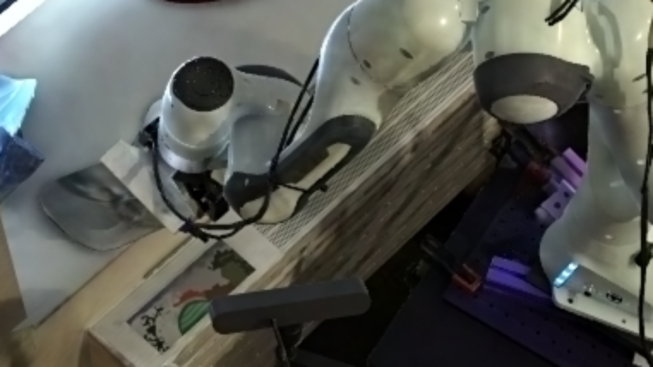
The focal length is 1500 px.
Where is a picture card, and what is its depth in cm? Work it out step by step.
Position in the image: (172, 300)
Opposite edges: (144, 338), (238, 254)
Apparent size = √((238 - 144)² + (338 - 254)²) = 126 px
Actual size ≈ 19.7 cm
Distance = focal length · actual size / apparent size = 1500 · 19.7 / 126 = 234.5 cm
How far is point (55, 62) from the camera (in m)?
2.192
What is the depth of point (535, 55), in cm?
148.1
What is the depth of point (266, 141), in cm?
176.6
